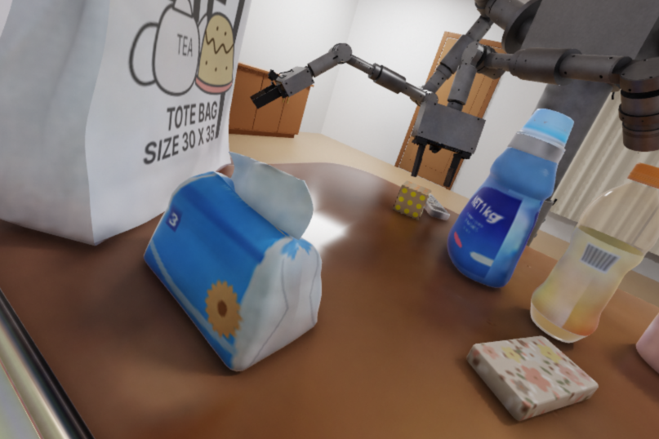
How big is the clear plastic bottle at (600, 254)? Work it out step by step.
True size ~ 19.0 cm
Edge pixels: (546, 333), (647, 186)
Size in pixels = sqrt((647 - 546)**2 + (333 - 186)**2) = 178 px
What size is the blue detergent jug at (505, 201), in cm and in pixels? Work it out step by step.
True size ~ 20.4 cm
Edge pixels: (468, 277), (536, 138)
Size in pixels = sqrt((536 - 468)**2 + (277 - 138)**2) = 155 px
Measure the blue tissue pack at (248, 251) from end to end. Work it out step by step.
True size ~ 15.8 cm
Edge pixels: (190, 177), (309, 329)
Size in pixels = sqrt((309 - 190)**2 + (329 - 177)**2) = 193 px
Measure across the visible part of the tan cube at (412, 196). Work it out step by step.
True size ~ 7.0 cm
Edge pixels: (405, 215), (417, 184)
Size in pixels = sqrt((417 - 405)**2 + (215 - 184)**2) = 33 px
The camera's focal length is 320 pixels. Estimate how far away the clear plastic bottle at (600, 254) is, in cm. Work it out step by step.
Distance from the camera = focal length * true size / size in pixels = 320 * 19.0 / 178 = 34.2 cm
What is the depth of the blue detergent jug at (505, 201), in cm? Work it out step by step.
Distance from the camera = focal length * true size / size in pixels = 320 * 20.4 / 155 = 42.1 cm
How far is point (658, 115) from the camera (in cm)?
43.7
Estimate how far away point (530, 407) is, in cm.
23.8
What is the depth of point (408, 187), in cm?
60.5
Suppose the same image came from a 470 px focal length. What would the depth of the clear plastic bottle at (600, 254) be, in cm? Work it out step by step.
Distance from the camera = focal length * true size / size in pixels = 470 * 19.0 / 178 = 50.2 cm
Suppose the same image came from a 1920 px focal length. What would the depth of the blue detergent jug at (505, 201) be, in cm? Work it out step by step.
Distance from the camera = focal length * true size / size in pixels = 1920 * 20.4 / 155 = 252.7 cm
